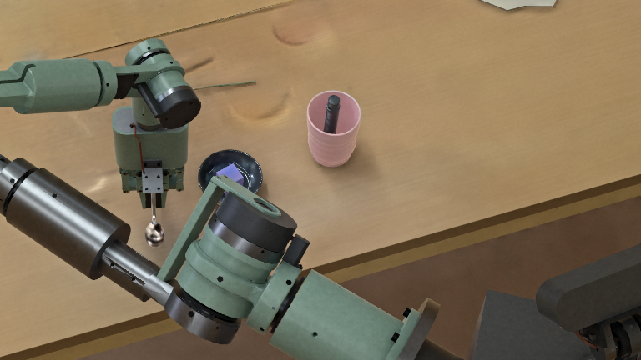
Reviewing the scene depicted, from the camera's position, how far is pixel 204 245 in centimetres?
198.1

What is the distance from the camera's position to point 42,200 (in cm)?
203.3

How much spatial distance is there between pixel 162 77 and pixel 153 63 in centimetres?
2.1

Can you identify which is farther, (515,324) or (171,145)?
(171,145)

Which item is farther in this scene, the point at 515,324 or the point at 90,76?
the point at 90,76

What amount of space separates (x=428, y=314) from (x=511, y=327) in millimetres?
89

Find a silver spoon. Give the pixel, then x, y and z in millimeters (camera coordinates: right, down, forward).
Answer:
[153,230], at (-230, 70, 2567)

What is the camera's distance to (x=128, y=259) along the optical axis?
2.024 metres

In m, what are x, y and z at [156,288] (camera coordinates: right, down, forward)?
(-0.178, 0.118, 2.011)

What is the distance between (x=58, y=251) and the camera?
2.037 m

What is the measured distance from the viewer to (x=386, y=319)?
1980mm

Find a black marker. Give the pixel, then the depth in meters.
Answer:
[332, 112], 2.615 meters

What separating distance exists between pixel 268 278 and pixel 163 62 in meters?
0.376

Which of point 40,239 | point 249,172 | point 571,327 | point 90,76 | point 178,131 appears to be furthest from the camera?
point 249,172

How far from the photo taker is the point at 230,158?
8.786 ft

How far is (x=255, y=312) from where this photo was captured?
197.0cm

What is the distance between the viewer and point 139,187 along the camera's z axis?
2527mm

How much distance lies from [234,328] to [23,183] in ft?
0.935

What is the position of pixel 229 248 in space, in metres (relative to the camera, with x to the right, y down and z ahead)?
(-0.096, 0.073, 1.958)
